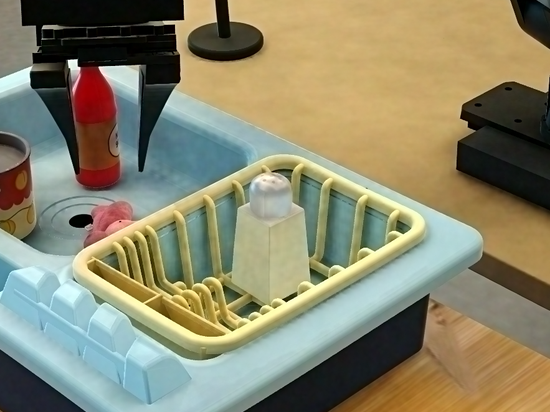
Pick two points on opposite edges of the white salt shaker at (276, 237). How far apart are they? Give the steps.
Real size ~ 4.5 cm
Endpoints: (234, 241), (306, 235)
Size in pixels = sqrt((306 - 234)**2 + (241 - 235)**2) = 72 px
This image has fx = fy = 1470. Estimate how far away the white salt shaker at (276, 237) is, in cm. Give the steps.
Distance from the camera = focal length * real size / size in pixels = 1470 * 4.5 / 72 = 91.9 cm
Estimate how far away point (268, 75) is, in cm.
133.3
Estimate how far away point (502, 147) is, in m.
1.15
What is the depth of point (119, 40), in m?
0.87
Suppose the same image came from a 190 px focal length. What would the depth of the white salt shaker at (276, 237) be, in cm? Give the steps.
Distance from the camera = focal length * real size / size in pixels = 190 * 4.5 / 72 = 11.9 cm
